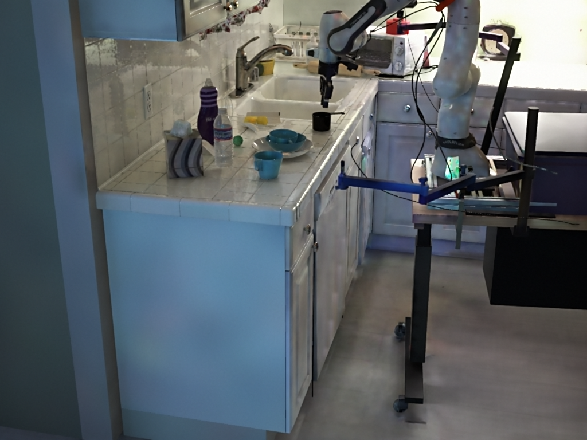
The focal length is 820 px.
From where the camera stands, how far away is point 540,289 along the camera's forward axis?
2.872 metres

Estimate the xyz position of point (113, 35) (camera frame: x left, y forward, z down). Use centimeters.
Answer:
(51.3, 234.5, -52.4)

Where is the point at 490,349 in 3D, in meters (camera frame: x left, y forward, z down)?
(-0.821, 3.434, 0.539)

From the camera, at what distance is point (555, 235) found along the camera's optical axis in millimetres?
2791

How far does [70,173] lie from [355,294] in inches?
69.62

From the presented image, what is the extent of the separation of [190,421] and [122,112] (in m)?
1.062

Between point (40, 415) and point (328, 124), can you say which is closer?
point (40, 415)

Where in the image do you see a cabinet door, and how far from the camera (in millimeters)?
[304,336], 2785 millimeters

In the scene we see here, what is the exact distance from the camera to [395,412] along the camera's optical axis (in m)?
3.023

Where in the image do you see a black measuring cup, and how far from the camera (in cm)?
(318, 120), 313.9 cm

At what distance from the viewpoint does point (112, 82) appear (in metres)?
2.587

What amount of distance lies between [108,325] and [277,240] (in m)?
0.683

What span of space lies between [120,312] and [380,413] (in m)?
1.026

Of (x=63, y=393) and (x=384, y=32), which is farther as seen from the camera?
(x=384, y=32)

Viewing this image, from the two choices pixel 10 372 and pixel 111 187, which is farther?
pixel 10 372

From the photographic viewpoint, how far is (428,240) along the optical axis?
9.817ft

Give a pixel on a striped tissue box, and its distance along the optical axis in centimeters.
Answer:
(183, 140), 262.3 centimeters

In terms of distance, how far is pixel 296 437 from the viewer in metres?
2.886

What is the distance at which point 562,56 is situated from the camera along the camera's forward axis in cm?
434.2

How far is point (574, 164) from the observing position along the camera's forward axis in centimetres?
263.5
